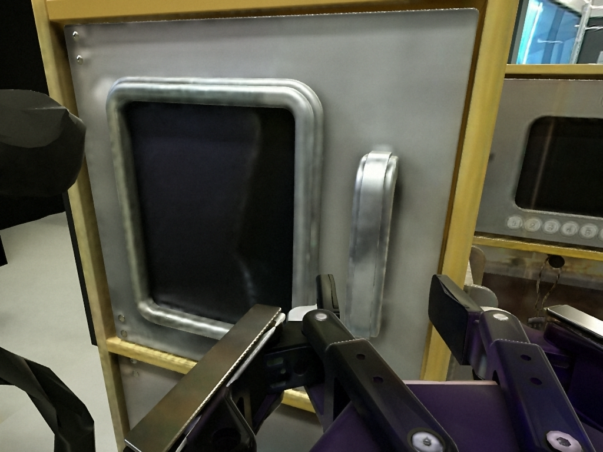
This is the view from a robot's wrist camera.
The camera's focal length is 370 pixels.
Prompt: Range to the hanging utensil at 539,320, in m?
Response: 0.512 m

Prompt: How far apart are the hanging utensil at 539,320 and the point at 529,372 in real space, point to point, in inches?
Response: 20.3 in

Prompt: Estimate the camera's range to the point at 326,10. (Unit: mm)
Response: 191 mm

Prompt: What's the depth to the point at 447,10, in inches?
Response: 6.5 in

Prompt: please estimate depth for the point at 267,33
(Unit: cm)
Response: 19.4 cm

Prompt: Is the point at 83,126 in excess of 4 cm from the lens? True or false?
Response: true

